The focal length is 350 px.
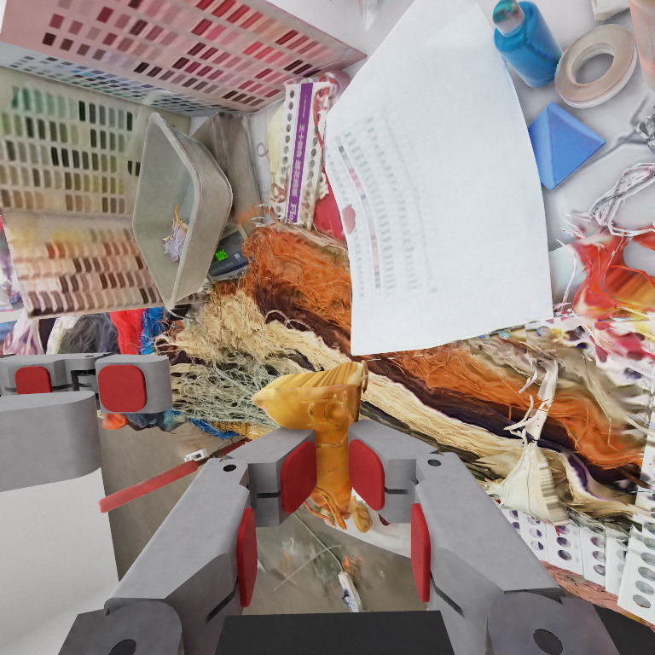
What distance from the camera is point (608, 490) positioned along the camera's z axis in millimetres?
271

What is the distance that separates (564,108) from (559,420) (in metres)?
0.26

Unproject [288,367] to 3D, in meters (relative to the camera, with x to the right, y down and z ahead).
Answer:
(-0.060, 0.061, 0.543)

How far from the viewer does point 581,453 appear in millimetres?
276

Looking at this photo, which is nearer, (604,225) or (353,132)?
(604,225)

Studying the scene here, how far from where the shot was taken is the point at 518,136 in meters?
0.31

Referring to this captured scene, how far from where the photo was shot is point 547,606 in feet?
0.30

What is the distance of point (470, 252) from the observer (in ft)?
1.15

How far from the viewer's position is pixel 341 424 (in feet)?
0.66

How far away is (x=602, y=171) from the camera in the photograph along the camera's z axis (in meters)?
0.28

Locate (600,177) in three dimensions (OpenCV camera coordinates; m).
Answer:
(0.221, -0.121, 0.283)

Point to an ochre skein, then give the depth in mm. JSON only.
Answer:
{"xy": [306, 406], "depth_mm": 189}

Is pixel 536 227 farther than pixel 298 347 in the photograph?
No

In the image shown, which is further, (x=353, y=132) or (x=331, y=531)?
(x=331, y=531)

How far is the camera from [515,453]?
0.31 metres

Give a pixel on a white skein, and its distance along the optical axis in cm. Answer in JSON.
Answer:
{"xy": [530, 487], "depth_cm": 29.1}

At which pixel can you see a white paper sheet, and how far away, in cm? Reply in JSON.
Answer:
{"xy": [390, 134], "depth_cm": 37.0}

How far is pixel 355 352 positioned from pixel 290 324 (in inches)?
5.76

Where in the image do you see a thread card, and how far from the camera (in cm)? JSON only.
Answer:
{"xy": [584, 541], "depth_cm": 30.5}

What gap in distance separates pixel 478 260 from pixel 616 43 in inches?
6.94

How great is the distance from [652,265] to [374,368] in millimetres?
258
